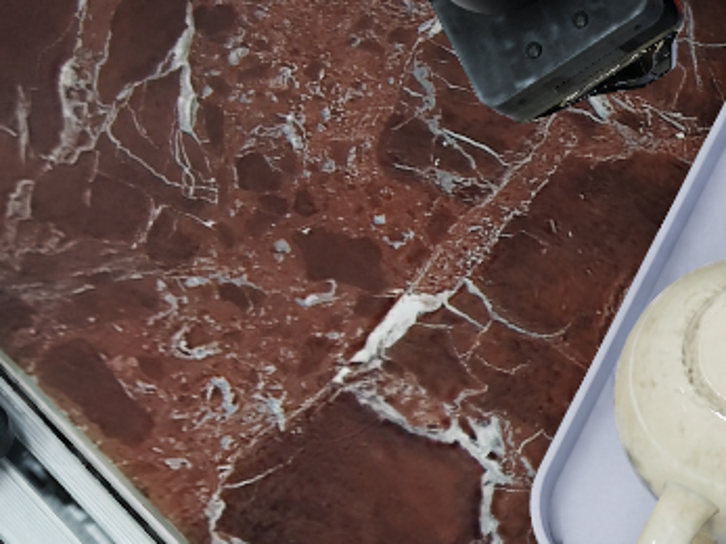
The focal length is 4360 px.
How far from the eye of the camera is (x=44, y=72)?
1676 mm

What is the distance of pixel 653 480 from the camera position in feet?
5.01

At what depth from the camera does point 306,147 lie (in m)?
1.65

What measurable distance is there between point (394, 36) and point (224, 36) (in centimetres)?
6.5

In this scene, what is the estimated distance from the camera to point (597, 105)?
1.65 m

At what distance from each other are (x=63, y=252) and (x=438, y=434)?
0.530 feet

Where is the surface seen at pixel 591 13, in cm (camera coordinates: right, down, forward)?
(7.2, -8.2, 138.0)

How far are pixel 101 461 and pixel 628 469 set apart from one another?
0.20m

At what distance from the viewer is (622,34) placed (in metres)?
1.38

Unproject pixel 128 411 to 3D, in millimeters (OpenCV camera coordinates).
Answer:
(-87, 52, 1618)

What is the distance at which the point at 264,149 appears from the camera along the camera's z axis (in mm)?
1655

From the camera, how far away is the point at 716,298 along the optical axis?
1515 mm

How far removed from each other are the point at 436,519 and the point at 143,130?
19.6cm

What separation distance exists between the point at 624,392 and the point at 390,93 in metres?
0.19

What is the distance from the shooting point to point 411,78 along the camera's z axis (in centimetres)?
166.0

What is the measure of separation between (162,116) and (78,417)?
12.6 cm

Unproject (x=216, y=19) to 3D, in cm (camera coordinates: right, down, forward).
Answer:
(-5.6, -9.7, 167.8)

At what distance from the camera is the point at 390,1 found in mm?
1674
